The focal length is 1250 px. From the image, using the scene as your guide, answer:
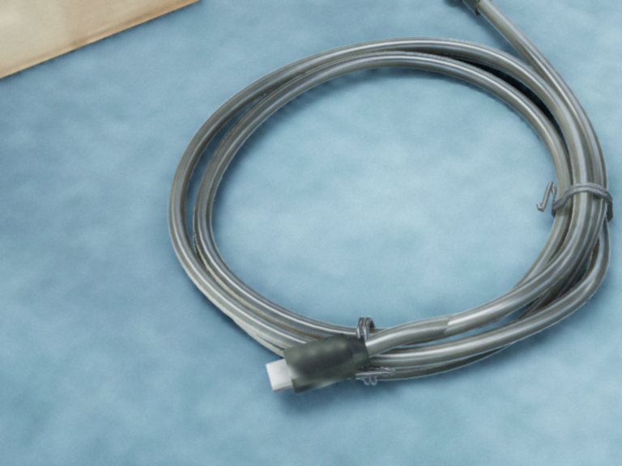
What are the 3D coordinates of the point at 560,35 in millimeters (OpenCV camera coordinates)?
(72, -57, 360)

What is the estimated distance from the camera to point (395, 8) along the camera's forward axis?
37.5cm

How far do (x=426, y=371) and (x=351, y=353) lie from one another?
20mm

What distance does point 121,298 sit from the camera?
12.40 inches

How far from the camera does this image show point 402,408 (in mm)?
285

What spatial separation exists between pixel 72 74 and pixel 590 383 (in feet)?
0.592

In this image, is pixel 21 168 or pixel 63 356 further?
pixel 21 168

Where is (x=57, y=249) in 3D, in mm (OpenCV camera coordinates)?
(-67, 4, 328)

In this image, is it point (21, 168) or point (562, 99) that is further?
point (21, 168)

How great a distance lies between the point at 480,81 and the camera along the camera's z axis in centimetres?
34.5

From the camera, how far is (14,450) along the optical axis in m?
0.289

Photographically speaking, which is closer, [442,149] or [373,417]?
[373,417]

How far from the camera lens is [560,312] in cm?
28.6

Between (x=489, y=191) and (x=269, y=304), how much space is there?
0.225 ft

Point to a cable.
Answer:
(576, 219)

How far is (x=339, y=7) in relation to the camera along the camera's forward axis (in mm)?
378

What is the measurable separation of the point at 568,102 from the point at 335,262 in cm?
7.5

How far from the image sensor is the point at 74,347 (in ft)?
1.006
